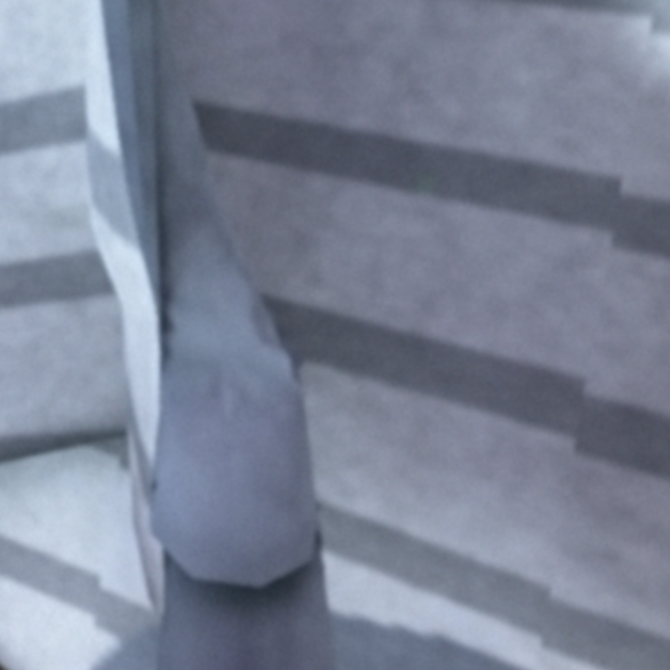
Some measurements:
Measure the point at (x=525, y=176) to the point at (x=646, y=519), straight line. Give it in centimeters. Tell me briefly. Roughly 4.5 cm.
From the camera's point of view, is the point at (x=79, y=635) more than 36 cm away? no
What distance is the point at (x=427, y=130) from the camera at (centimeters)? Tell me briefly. It's roughly 17.0 cm from the lens.
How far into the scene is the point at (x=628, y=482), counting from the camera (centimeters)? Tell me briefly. Roughly 16.2 cm.
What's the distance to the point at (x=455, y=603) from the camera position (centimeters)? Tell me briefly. I'd say 17.6 cm.
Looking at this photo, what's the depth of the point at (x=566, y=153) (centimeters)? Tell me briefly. It's roughly 16.1 cm from the lens.
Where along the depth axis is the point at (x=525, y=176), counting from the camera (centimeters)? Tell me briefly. I'd say 16.4 cm.
